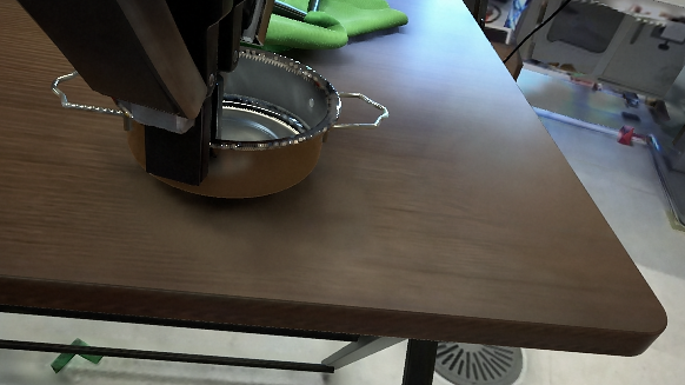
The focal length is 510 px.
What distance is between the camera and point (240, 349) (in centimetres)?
97.4

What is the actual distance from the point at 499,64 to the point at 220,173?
28.4 centimetres

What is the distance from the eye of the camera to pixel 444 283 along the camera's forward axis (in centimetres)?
20.8

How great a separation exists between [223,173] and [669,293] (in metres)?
1.441

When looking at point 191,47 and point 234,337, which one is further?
point 234,337

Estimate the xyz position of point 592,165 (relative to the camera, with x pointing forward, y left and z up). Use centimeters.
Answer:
(175.8, -83.9, 9.0)

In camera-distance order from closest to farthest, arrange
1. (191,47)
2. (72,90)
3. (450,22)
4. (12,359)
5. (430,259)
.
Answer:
(191,47)
(430,259)
(72,90)
(450,22)
(12,359)

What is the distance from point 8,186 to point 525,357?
3.526 ft

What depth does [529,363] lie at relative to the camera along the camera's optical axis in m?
1.072

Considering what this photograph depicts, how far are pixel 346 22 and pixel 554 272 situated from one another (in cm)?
25.0

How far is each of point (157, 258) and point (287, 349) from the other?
84.9 cm

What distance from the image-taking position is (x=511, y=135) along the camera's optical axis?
1.043 feet

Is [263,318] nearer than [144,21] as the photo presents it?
No

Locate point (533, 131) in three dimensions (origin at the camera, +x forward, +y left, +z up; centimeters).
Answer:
(32.8, -12.0, 3.8)

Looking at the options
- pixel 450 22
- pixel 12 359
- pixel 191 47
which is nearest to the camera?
pixel 191 47

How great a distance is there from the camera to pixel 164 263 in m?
0.190

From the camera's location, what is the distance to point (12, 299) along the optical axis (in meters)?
0.180

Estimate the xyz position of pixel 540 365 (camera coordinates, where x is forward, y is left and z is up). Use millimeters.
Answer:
(1072, -410, -359)

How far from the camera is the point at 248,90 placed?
0.275 metres

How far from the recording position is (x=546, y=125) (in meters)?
1.930

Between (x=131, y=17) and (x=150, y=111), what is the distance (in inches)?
2.38

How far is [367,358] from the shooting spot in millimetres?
1009

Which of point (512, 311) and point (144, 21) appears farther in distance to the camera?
point (512, 311)
